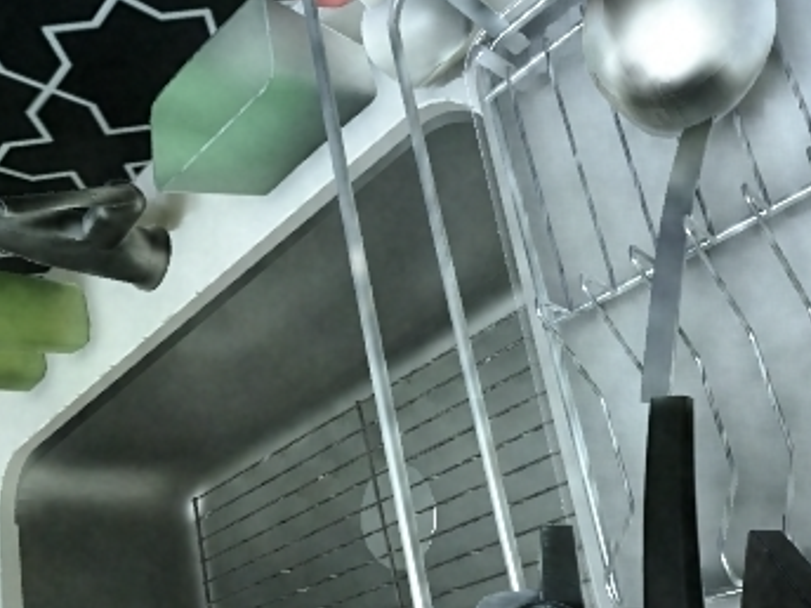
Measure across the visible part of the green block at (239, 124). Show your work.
Real size: about 12.3 cm
Edges: (239, 7), (239, 195)
Size in pixels = 195 - 7 = 188 px
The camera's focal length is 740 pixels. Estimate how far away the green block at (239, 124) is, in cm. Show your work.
Depth = focal length * real size / size in pixels = 740 * 12.3 / 188 = 48.4 cm
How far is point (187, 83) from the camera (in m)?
0.499
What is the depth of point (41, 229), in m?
0.561
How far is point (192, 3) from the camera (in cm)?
52.7
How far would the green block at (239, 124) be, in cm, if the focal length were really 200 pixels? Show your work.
Depth = focal length * real size / size in pixels = 200 * 12.3 / 188 = 13.1 cm
